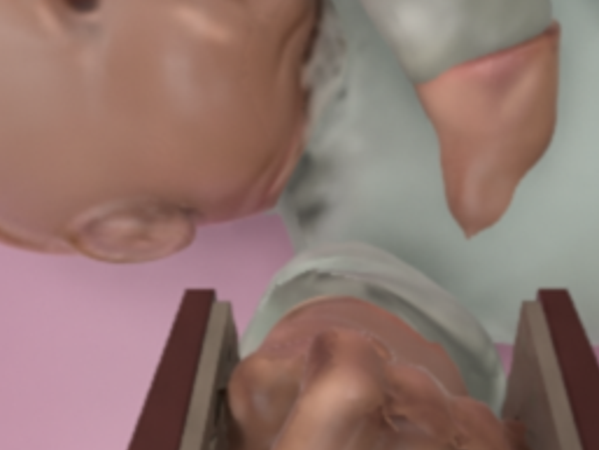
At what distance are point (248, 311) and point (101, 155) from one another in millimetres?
106

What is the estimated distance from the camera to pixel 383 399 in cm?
7.5

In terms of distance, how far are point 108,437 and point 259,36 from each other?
173 millimetres

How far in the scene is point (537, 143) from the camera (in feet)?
0.654

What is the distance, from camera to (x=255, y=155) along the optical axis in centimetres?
20.4

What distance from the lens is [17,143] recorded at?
0.646ft

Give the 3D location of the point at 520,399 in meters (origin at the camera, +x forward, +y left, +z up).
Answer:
(0.089, -0.026, -0.021)

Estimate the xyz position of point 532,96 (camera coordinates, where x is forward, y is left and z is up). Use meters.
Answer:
(0.192, -0.059, 0.032)

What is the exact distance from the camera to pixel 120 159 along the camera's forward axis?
204mm

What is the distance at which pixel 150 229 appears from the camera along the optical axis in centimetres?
21.3

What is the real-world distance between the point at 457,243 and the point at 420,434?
140mm

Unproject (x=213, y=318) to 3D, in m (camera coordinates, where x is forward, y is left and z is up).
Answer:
(0.090, 0.010, -0.011)

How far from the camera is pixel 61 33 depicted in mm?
189

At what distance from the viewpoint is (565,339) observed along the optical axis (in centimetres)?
8.3

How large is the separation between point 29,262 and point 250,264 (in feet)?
0.281

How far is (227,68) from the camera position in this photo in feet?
0.617
